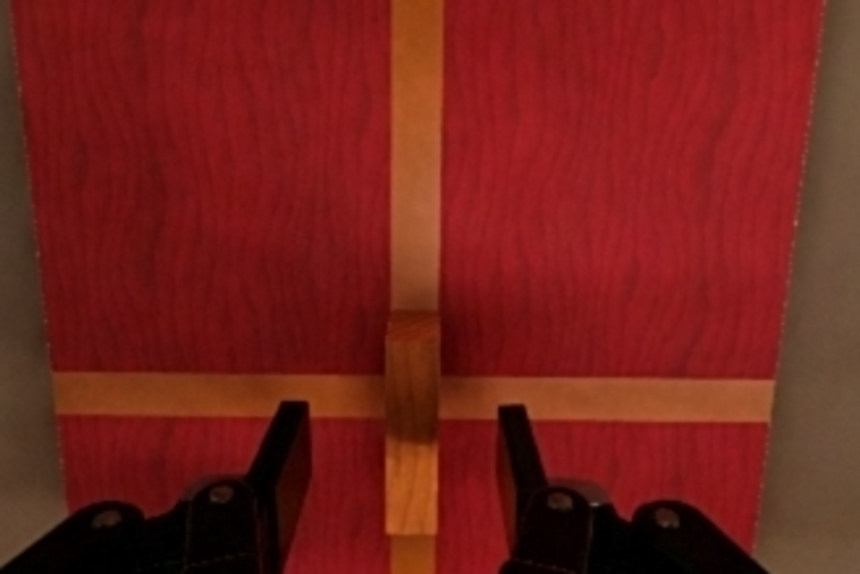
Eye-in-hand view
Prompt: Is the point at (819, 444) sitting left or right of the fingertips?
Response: right

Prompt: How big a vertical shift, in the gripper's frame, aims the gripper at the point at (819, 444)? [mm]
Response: 31 mm down

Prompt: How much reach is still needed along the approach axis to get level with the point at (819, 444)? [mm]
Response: 47 mm

